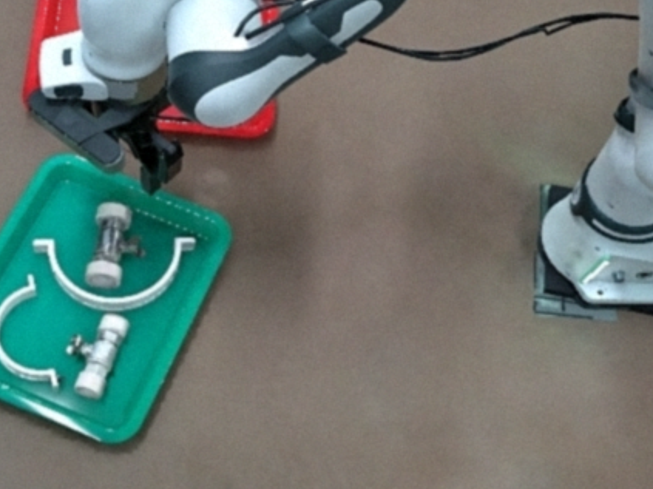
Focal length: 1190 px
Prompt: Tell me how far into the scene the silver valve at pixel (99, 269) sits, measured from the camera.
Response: 1.46 metres

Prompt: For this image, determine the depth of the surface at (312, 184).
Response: 1.62 metres

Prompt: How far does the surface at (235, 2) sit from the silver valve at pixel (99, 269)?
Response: 0.45 metres

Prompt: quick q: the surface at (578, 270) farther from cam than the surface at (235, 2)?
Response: Yes

